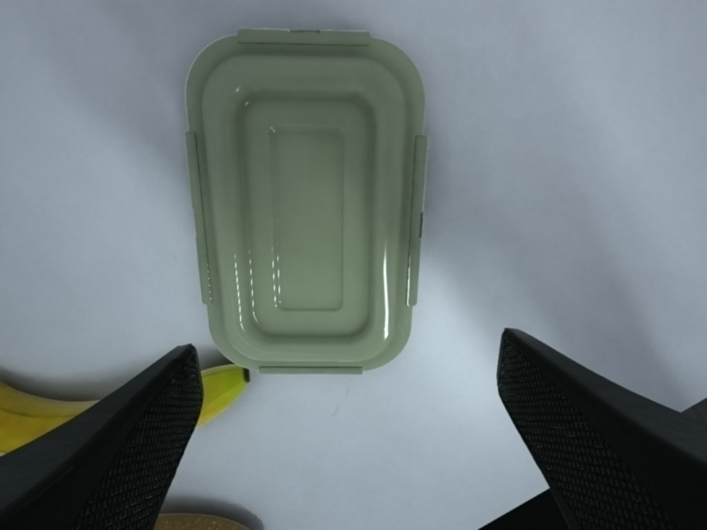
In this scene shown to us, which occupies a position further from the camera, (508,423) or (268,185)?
(508,423)

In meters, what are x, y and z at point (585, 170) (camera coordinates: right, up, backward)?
(0.135, 0.055, -0.208)

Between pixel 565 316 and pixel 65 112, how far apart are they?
12.58 inches

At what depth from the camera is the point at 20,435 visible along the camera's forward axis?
0.215m

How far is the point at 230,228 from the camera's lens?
0.158m

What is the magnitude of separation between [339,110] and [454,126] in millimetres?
81

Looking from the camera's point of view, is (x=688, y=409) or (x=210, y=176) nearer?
(x=210, y=176)

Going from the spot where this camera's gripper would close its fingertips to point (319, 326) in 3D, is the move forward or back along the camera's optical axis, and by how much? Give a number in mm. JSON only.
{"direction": "forward", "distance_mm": 63}

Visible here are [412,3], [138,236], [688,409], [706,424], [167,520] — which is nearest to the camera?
[706,424]

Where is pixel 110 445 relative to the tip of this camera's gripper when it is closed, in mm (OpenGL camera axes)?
(-47, -4, 45)

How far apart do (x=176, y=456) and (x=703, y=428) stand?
11.7cm

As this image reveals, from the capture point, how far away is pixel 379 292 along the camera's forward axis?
0.550ft

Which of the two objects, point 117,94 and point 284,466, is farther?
point 284,466

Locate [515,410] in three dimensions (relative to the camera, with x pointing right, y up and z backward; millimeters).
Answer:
(48, -43, -107)

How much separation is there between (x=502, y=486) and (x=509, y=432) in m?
0.049

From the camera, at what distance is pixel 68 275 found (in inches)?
8.69

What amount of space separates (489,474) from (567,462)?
22.0cm

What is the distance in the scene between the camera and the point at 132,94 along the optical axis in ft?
0.636

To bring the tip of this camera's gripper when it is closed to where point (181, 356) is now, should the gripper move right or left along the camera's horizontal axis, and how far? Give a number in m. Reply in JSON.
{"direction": "left", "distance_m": 0.047}

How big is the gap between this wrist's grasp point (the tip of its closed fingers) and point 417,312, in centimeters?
12.3

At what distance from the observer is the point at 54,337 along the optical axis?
0.232 metres

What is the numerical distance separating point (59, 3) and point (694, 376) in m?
0.442

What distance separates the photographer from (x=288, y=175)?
0.160 metres

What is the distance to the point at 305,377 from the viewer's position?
0.243m

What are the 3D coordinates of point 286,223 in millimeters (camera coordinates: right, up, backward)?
(-31, 19, -165)

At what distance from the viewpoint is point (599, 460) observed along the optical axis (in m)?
0.074

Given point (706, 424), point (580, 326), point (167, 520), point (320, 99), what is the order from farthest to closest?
1. point (167, 520)
2. point (580, 326)
3. point (320, 99)
4. point (706, 424)
